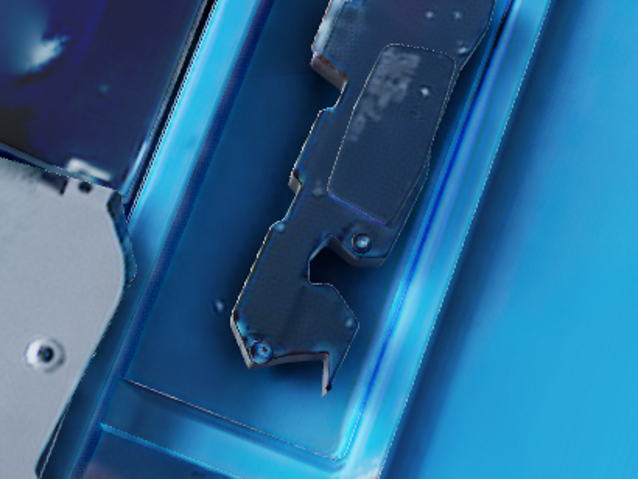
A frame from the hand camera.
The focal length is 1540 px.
Measured from the camera, the spot at pixel [534, 53] is 20.1 centimeters away.
distance from the spot at pixel [52, 143] to the dark square near [55, 28] is roughly 1.4 centimeters
As the crow flies, the black speaker assembly near [372, 126] to the spot at pixel [433, 386] is 3.3 centimeters.
The spot at pixel [433, 386] appears at a camera distance of 19.1 centimeters.
The 3D distance between the spot at pixel [470, 218] and the spot at pixel [534, 53] comes to 2.4 centimeters.
The depth of the black speaker assembly near [372, 126] is 18.8 centimeters.
